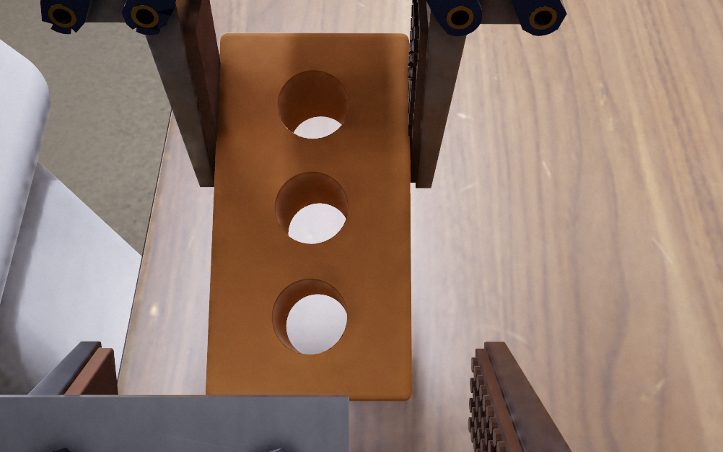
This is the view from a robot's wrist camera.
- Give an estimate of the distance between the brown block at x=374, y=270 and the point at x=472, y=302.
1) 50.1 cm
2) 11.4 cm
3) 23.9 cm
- 2)
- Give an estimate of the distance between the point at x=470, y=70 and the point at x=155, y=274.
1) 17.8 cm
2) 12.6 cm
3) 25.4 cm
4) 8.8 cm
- 1)
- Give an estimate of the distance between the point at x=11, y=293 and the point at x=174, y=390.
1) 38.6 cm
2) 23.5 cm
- 1)
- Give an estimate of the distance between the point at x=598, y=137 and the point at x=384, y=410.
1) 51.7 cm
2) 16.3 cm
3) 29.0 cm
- 2)
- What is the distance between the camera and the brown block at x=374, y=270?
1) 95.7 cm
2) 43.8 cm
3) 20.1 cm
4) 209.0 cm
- 3)
